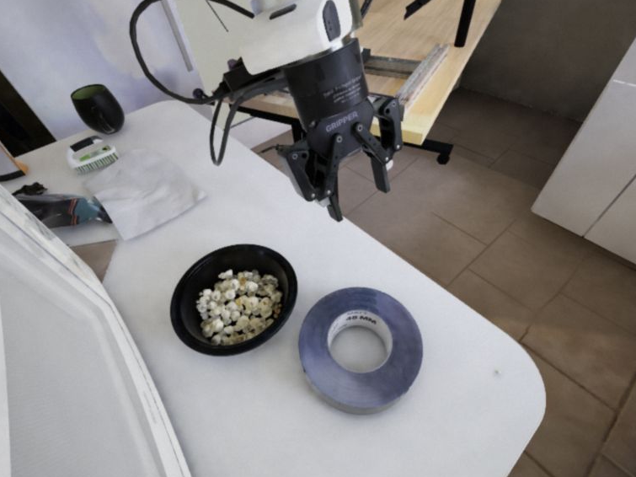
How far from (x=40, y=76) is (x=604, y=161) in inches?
86.29

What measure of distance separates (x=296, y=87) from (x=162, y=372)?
0.410 m

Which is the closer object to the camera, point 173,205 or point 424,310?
point 424,310

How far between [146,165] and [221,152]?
0.544 meters

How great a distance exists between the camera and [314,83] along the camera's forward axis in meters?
0.266

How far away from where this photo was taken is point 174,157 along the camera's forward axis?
78.4 cm

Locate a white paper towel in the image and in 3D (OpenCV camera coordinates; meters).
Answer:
(164, 191), at (-0.343, -0.105, 0.692)

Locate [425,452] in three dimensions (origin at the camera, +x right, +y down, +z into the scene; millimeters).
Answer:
(122, 242, 350)

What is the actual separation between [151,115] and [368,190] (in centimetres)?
115.3

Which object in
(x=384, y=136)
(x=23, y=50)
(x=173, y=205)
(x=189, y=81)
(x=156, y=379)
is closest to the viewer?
(x=384, y=136)

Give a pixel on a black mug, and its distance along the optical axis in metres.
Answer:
[93, 115], 0.816 metres

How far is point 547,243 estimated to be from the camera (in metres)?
1.429

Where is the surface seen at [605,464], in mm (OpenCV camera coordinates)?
(843, 663, 906)

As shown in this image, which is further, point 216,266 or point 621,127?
point 621,127

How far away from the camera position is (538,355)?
1117 millimetres

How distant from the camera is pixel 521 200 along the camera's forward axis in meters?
1.624

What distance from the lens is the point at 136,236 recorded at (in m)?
0.610

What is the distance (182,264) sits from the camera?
55.5 cm

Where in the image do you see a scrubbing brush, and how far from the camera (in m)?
(92, 161), 0.759 m

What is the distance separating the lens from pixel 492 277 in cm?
133.7
